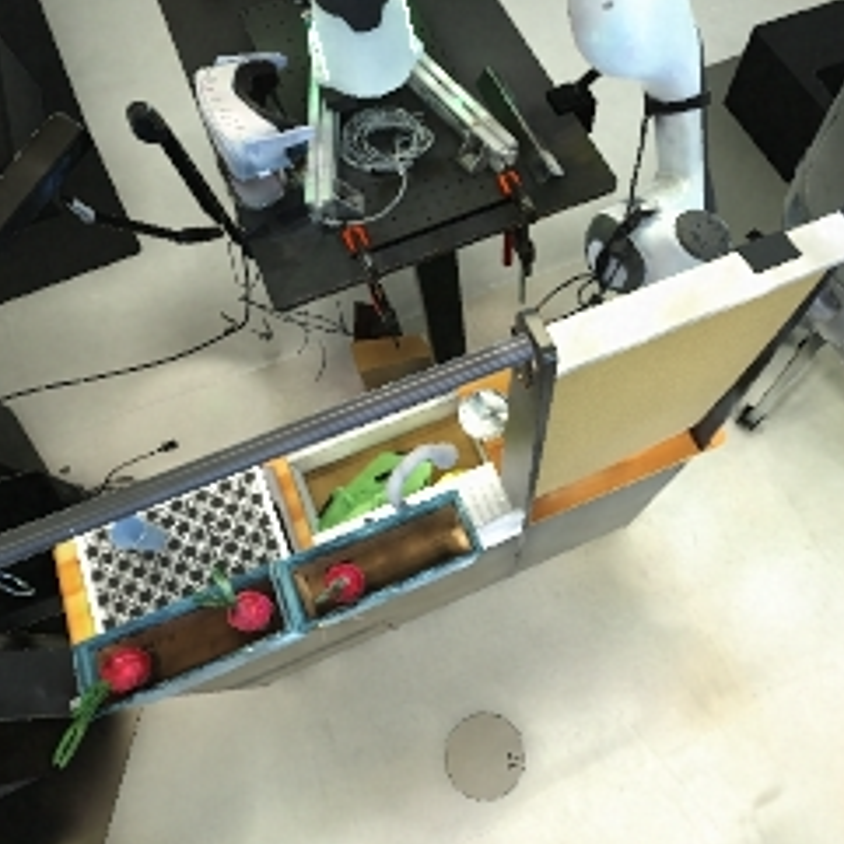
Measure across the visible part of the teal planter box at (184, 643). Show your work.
Physical size ≈ 11.2 cm
Edges: (169, 606), (201, 682)
Size in the image = √((201 − 169)² + (682 − 606)²) = 82 px
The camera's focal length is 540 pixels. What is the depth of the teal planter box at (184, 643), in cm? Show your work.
Depth = focal length × physical size / size in the image = 540 × 11.2 / 82 = 73.8 cm
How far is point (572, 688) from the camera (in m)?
1.352
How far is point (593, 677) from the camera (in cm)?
135.9
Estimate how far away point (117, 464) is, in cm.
153.8
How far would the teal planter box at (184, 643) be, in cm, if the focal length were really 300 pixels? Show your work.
Depth = focal length × physical size / size in the image = 300 × 11.2 / 82 = 41.0 cm
